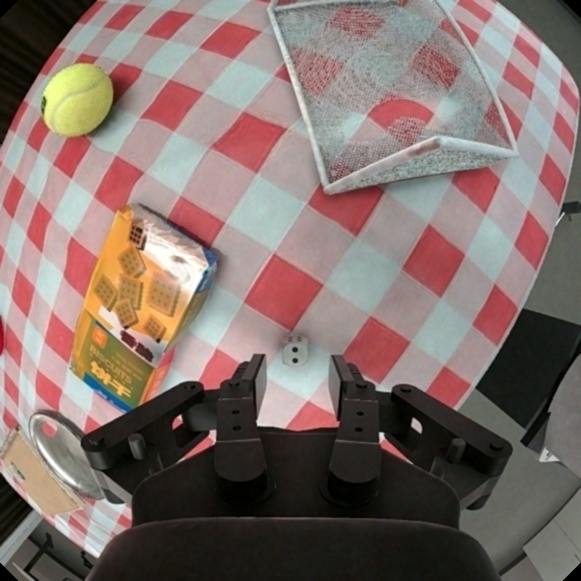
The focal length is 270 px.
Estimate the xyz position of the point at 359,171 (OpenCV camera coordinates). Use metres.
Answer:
(0.038, -0.066, 0.138)

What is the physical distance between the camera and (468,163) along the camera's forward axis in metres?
0.147

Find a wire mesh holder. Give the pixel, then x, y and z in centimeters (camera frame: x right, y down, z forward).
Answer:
[490, 152], at (11.1, -7.7, 11.1)

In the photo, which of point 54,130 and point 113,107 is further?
point 113,107

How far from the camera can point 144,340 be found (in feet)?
0.572

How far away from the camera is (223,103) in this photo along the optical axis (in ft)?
0.568

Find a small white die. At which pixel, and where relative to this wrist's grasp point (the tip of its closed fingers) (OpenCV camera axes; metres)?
(294,348), offset (-0.001, -0.009, 0.029)

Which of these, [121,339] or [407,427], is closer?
[407,427]

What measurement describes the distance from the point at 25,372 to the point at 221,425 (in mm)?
336

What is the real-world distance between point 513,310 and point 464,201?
105 millimetres

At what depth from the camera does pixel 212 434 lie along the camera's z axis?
208mm

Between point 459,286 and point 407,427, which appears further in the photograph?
point 459,286

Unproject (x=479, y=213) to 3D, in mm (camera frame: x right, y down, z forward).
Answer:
(151, -61, 177)

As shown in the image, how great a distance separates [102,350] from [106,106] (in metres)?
0.199

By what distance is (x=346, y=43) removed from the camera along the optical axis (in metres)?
0.161

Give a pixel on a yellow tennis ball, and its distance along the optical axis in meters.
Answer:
[73, 108], 0.126 meters

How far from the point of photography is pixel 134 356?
0.176 metres

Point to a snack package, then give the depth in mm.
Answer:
[158, 271], 167 mm

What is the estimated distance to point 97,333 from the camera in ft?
0.574

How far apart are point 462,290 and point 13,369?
503 mm

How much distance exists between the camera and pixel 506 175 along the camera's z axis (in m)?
0.172
